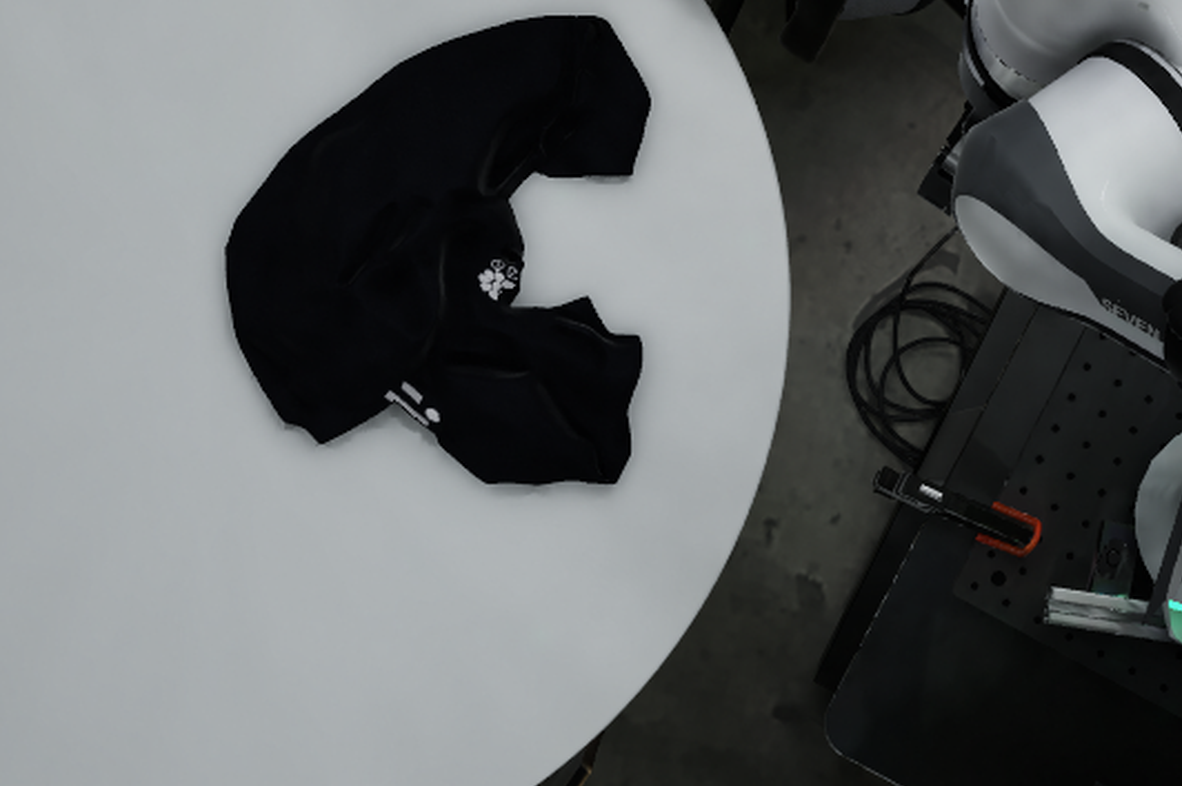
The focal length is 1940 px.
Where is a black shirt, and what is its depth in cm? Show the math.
Location: (327, 311)
Edge pixels: (429, 430), (442, 42)
Apparent size = √((442 − 429)² + (430 − 42)²) = 388 px
Actual size ≈ 30.1 cm
Depth = focal length × actual size ÷ apparent size = 1940 × 30.1 ÷ 388 = 150.5 cm
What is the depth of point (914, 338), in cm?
224.9
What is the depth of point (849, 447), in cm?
222.4
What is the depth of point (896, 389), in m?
2.238
